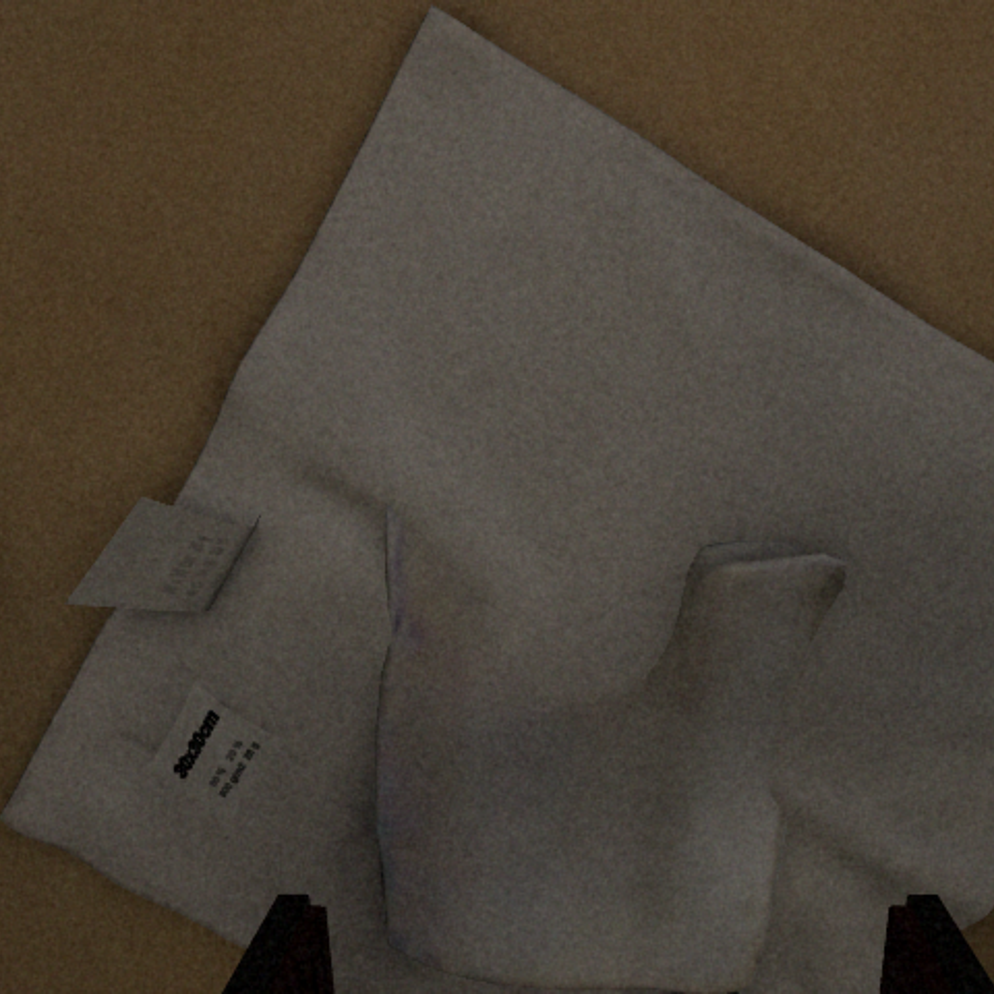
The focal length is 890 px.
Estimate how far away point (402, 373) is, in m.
0.26
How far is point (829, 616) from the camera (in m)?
0.28
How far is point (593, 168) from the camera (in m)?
0.24
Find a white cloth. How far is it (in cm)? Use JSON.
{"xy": [473, 785], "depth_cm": 28.5}
